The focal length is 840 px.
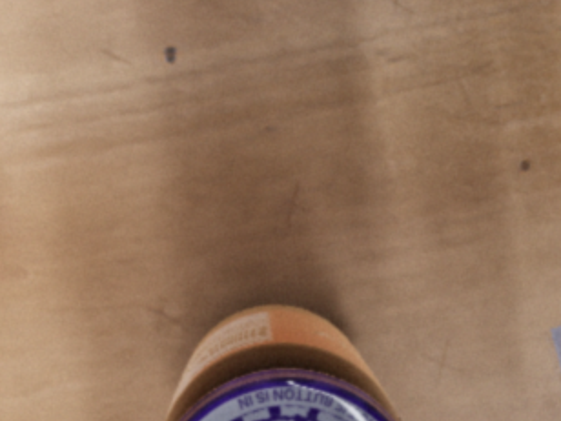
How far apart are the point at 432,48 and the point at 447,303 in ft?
0.33

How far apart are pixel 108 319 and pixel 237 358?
114 millimetres

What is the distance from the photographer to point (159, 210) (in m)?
0.32

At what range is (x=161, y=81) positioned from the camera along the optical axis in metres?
0.32

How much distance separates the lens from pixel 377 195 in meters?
0.33

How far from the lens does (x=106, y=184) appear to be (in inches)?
12.75

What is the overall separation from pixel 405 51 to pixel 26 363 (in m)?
0.19

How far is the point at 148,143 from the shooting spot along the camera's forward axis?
0.32 m

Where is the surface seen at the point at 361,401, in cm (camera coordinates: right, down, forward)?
(1.9, 4.5, 19.6)

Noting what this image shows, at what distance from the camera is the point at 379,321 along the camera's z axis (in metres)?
0.33

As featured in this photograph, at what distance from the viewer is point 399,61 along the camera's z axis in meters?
0.33

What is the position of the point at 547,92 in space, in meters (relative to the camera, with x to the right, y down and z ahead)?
(0.103, -0.046, 0.329)

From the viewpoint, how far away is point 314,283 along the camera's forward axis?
0.33 m

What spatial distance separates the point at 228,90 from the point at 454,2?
93mm

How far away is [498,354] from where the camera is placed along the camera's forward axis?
329mm

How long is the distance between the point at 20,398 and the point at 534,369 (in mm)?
203

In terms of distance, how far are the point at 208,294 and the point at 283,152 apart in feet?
0.20

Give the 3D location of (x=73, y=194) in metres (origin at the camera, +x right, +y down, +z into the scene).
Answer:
(-0.080, -0.006, 0.323)
